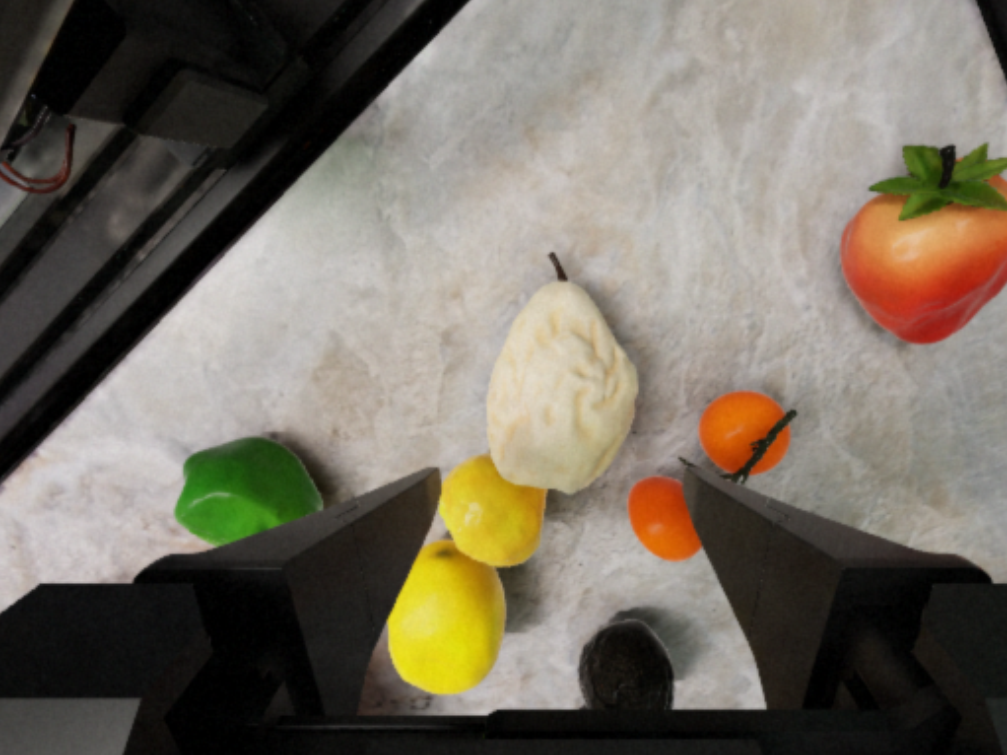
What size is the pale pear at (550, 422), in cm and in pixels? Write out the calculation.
True size ~ 7.8 cm
Opposite edges: (524, 484), (599, 311)
Apparent size = sqrt((599 - 524)**2 + (484 - 311)**2) = 189 px
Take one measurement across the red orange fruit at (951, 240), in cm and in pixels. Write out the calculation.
True size ~ 6.5 cm
Opposite edges: (879, 181), (1004, 284)
Apparent size = sqrt((1004 - 879)**2 + (284 - 181)**2) = 162 px
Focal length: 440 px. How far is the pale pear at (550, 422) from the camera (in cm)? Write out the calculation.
Distance from the camera = focal length * true size / apparent size = 440 * 7.8 / 189 = 18.2 cm
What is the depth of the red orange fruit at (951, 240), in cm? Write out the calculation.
Distance from the camera = focal length * true size / apparent size = 440 * 6.5 / 162 = 17.7 cm
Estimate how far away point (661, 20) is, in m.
0.175
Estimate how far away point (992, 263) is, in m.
0.158
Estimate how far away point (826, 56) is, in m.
0.179
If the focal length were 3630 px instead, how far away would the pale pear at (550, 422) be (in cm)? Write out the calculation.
Distance from the camera = focal length * true size / apparent size = 3630 * 7.8 / 189 = 149.8 cm
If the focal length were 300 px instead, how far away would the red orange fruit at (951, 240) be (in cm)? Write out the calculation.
Distance from the camera = focal length * true size / apparent size = 300 * 6.5 / 162 = 12.0 cm
